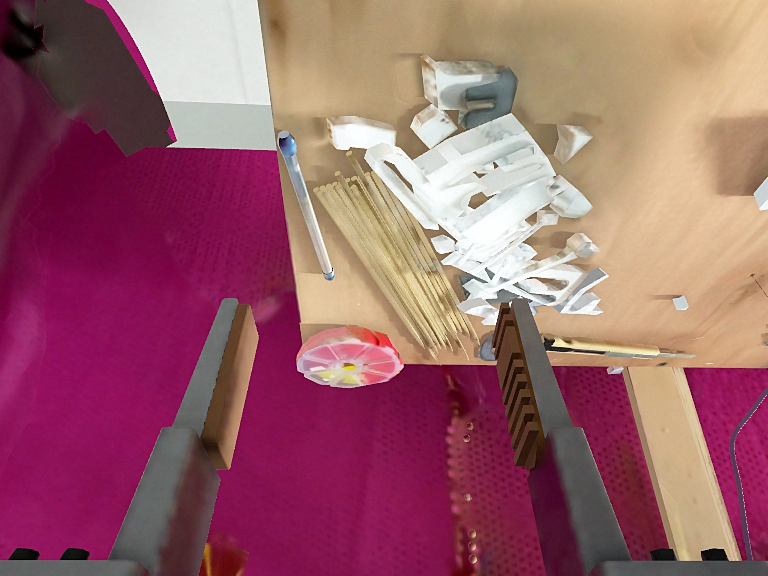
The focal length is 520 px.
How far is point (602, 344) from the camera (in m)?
0.524
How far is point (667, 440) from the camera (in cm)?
54.3
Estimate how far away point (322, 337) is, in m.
0.492
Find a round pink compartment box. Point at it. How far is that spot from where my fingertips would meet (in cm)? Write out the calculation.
Where the fingertips would meet: at (375, 320), depth ≈ 13.7 cm
Round pink compartment box: at (370, 358), depth ≈ 51.0 cm
Forward = object depth − fingertip depth = 51.0 − 13.7 = 37.3 cm
Right of the fingertips ≈ -1.1 cm
Down from the fingertips ≈ 6.1 cm
Distance = √(forward² + right² + down²) = √(37.3² + (-1.1)² + 6.1²) = 37.8 cm
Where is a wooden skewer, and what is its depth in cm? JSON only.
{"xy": [371, 269], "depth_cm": 41.4}
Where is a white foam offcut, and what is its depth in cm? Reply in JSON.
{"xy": [408, 171], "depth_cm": 31.3}
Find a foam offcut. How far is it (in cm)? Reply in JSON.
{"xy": [577, 205], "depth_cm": 35.3}
